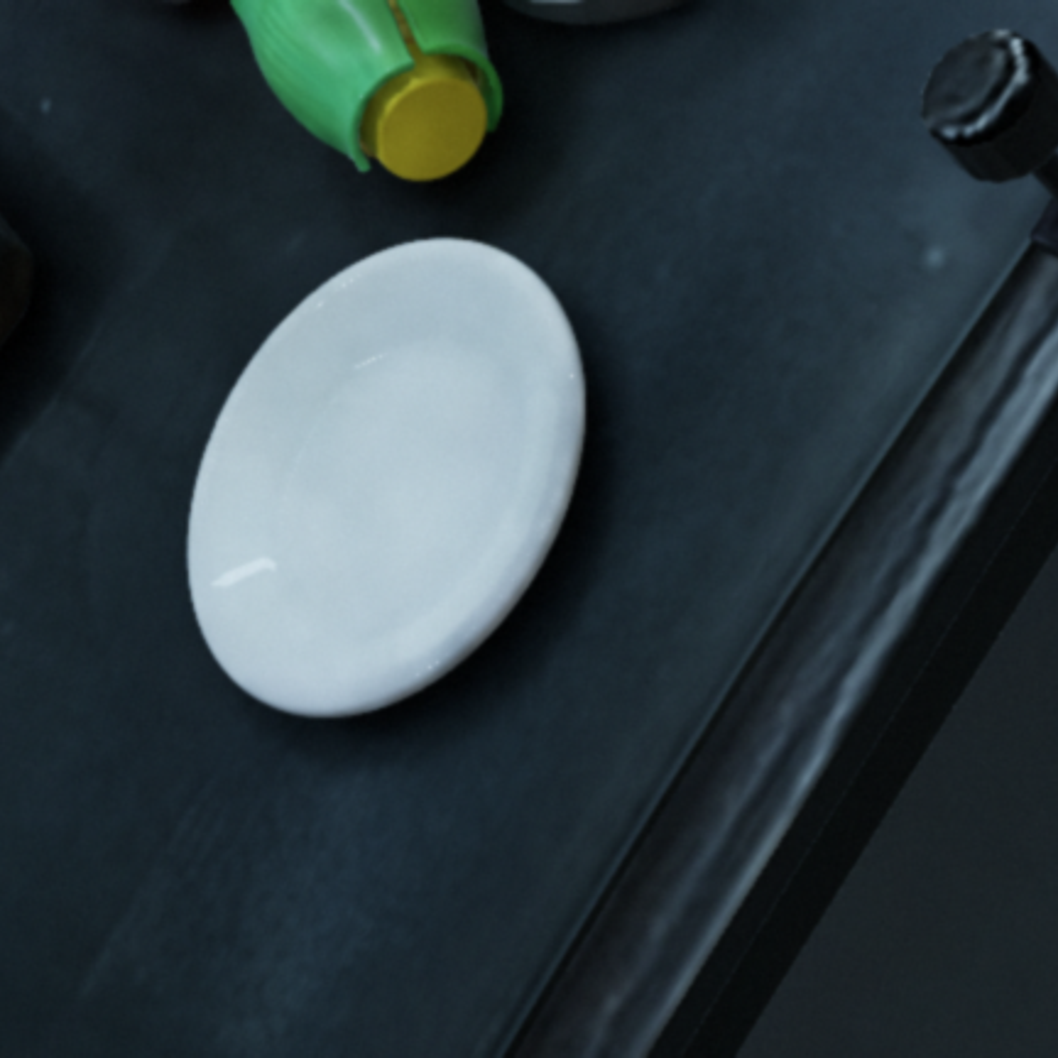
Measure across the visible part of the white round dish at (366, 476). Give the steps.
True span ≈ 9.9 cm
Edge pixels: (272, 707), (500, 250)
Span in pixels = √((500 - 272)² + (707 - 250)²) = 511 px
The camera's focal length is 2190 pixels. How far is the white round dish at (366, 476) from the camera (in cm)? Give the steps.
Depth = focal length × true span / span in pixels = 2190 × 9.9 / 511 = 42.4 cm
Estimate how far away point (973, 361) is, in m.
0.38
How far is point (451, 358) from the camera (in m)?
0.44
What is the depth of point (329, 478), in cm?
44.7
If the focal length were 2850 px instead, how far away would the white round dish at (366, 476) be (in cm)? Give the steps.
Depth = focal length × true span / span in pixels = 2850 × 9.9 / 511 = 55.2 cm
